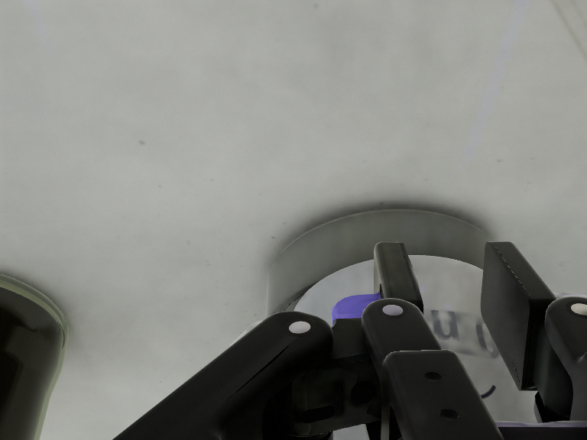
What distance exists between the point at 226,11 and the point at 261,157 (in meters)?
0.06

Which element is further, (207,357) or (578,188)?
(207,357)

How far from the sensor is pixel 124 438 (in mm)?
90

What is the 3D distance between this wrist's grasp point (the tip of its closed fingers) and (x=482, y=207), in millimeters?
94

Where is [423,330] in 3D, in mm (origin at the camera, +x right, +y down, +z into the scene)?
(24, 20, 116)

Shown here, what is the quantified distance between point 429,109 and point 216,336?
17.8 cm

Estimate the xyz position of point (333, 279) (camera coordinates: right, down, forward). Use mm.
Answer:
(14, 21, 229)

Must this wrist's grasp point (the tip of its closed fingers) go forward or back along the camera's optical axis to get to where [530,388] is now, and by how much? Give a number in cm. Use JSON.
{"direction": "back", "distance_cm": 3.3}

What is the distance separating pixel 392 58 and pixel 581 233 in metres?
0.13

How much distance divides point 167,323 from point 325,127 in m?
0.15

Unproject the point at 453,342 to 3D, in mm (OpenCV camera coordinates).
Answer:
(51, 39, 202)

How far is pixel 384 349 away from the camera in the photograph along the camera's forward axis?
110 mm

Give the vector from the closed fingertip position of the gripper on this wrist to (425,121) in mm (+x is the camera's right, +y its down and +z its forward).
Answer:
(6, -48, 49)

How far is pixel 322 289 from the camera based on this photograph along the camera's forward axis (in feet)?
0.76

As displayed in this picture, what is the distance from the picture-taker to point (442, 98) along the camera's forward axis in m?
0.21

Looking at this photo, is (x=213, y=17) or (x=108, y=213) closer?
(x=213, y=17)

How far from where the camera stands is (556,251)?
0.28 metres

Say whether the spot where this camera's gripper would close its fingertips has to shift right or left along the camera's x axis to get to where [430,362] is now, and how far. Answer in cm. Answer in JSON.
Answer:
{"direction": "left", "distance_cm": 1.8}

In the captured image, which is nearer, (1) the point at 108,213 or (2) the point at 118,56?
(2) the point at 118,56

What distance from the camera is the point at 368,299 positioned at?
0.461 feet

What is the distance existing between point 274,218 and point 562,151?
11.2cm

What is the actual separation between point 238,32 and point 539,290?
0.11 meters

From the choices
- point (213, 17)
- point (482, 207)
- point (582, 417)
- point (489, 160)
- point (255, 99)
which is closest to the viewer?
point (582, 417)

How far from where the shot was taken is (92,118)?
0.22 m

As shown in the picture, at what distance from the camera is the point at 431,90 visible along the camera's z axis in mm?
209

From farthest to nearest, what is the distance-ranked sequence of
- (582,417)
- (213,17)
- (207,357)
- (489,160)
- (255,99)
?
1. (207,357)
2. (489,160)
3. (255,99)
4. (213,17)
5. (582,417)

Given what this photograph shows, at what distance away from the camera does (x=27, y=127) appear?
0.22 meters
